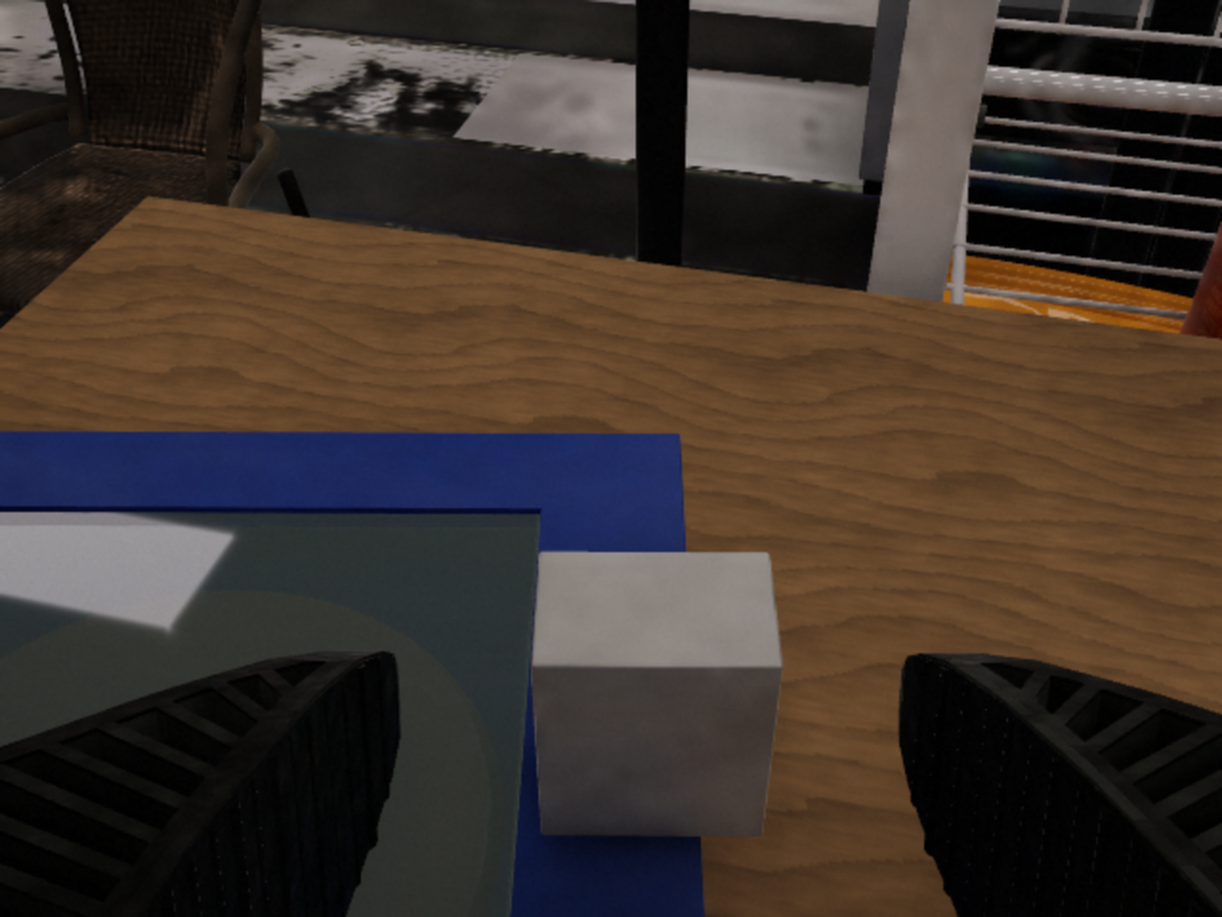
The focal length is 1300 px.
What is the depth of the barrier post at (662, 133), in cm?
153.9
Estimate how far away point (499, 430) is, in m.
0.206
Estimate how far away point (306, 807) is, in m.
0.080
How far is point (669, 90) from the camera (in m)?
1.494
